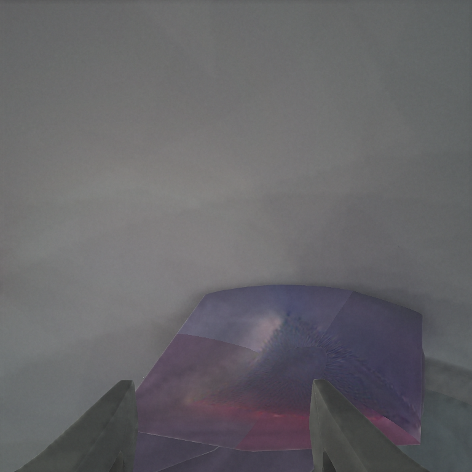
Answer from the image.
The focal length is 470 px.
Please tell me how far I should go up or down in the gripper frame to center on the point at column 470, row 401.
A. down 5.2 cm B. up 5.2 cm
A
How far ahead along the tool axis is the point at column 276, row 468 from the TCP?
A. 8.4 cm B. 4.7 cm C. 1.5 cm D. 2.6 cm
B
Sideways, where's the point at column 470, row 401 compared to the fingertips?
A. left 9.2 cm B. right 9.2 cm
B
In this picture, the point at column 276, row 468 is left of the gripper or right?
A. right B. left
A
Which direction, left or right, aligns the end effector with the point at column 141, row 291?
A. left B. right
A
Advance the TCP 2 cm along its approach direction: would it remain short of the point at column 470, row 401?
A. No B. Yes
B
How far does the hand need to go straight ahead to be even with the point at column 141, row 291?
1.5 cm.
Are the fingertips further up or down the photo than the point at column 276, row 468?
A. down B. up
B
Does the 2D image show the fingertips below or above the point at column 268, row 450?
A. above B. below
A
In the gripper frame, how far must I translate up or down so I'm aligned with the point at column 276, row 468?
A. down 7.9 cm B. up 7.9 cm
A
